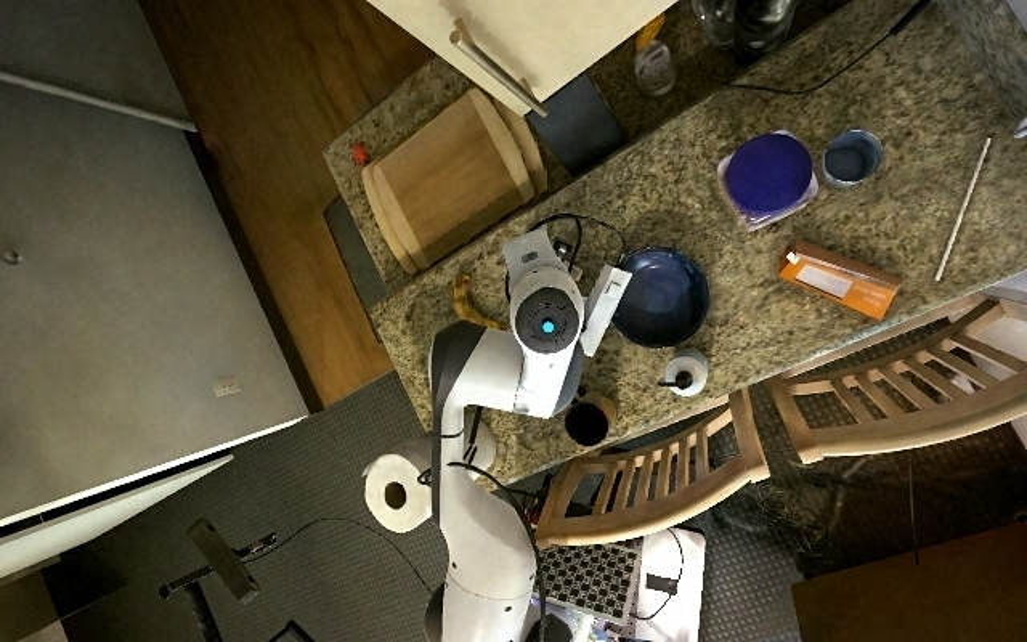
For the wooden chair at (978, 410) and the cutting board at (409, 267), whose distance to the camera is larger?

It's the cutting board.

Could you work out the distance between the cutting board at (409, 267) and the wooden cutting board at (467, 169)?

About 28.0cm.

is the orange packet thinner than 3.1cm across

no

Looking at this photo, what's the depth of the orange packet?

That's 85.8cm.

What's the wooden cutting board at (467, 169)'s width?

I'd estimate 36.9cm.

